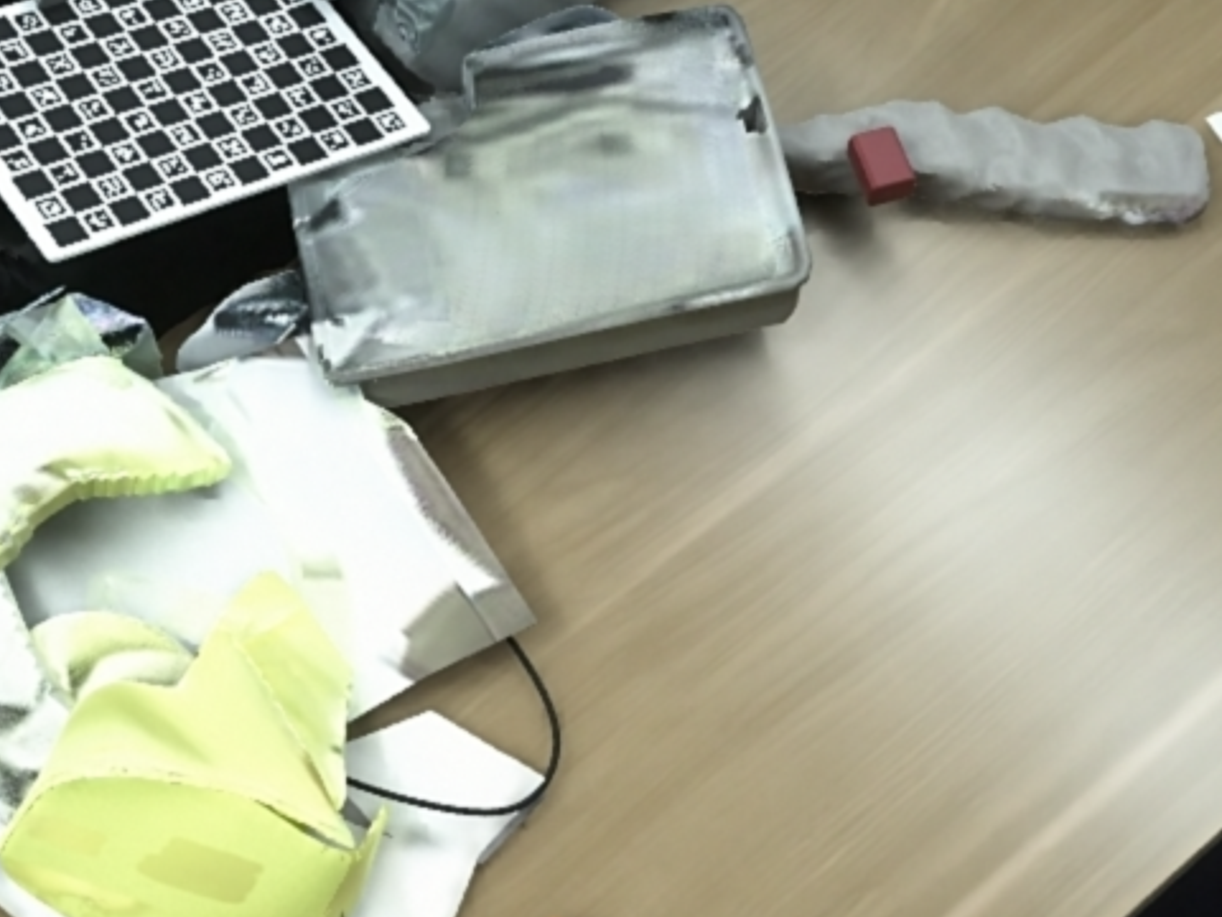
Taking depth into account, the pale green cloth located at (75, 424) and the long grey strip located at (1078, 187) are 64.4 cm apart.
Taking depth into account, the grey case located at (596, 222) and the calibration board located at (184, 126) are 26.3 cm apart.
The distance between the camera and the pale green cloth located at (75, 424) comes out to 104.8 cm.
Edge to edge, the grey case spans 30.0 cm.
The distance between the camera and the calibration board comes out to 112.2 cm.
